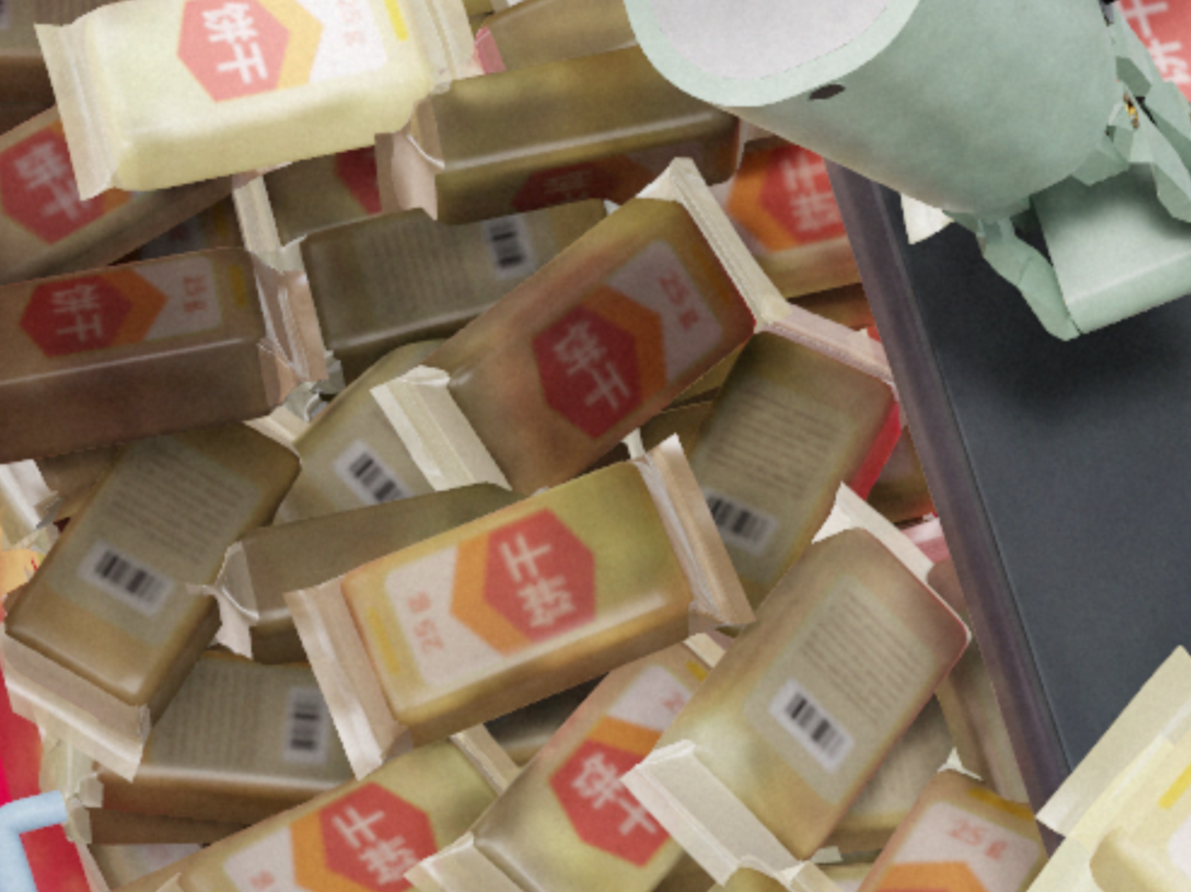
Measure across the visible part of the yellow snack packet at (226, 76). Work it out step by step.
Real size ≈ 9.1 cm
Endpoints: (60, 111), (470, 27)
Apparent size = √((470 - 60)² + (111 - 27)²) = 419 px
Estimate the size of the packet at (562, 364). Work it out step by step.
Real size ≈ 8.6 cm
Endpoints: (423, 471), (736, 233)
Apparent size = √((736 - 423)² + (471 - 233)²) = 393 px
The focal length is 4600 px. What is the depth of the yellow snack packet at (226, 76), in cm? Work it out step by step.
Depth = focal length · real size / apparent size = 4600 · 9.1 / 419 = 99.9 cm
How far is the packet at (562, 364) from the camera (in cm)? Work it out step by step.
Depth = focal length · real size / apparent size = 4600 · 8.6 / 393 = 100.7 cm
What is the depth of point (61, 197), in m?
0.98
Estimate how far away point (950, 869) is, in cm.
94.2
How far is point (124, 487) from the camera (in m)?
0.96
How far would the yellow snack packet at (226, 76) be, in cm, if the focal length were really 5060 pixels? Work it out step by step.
Depth = focal length · real size / apparent size = 5060 · 9.1 / 419 = 109.9 cm
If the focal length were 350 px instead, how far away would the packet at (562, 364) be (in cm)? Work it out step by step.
Depth = focal length · real size / apparent size = 350 · 8.6 / 393 = 7.7 cm
